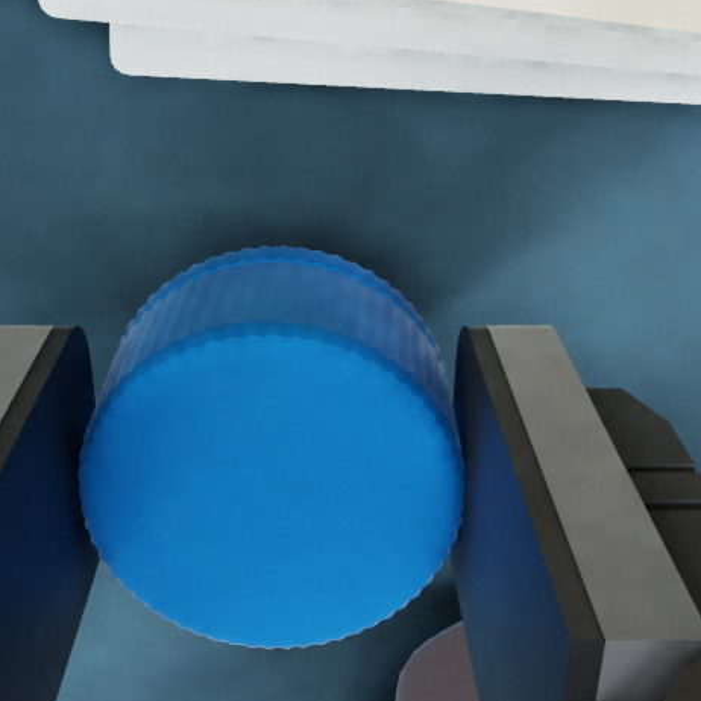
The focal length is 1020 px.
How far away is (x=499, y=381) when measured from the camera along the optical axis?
0.070m

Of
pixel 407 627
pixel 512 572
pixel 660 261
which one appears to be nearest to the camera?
pixel 512 572

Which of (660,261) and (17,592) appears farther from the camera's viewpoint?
(660,261)

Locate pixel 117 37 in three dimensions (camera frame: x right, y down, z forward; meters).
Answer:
(-0.020, -0.027, 0.087)

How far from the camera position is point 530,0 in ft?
0.276

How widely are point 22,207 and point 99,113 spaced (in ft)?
0.041

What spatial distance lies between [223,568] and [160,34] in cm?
4.5

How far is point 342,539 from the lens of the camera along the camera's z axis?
80 millimetres

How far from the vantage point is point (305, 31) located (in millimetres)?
87

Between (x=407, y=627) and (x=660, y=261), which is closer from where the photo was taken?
(x=660, y=261)

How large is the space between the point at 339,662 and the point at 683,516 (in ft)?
0.277

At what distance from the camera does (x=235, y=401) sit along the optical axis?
0.244ft

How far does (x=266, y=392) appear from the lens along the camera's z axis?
0.074 m

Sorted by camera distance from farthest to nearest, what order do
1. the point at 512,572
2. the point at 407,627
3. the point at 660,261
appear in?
1. the point at 407,627
2. the point at 660,261
3. the point at 512,572

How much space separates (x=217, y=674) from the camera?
13.8cm

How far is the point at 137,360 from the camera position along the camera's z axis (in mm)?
75

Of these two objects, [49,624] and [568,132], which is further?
[568,132]

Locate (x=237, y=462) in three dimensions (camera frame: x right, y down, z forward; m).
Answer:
(-0.009, 0.008, 0.077)

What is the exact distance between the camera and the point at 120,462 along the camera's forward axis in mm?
77

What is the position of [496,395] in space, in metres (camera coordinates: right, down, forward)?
(0.010, 0.003, 0.068)

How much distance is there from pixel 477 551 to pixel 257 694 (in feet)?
0.255

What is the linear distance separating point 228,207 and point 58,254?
18 millimetres

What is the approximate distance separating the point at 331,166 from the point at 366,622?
0.139 feet
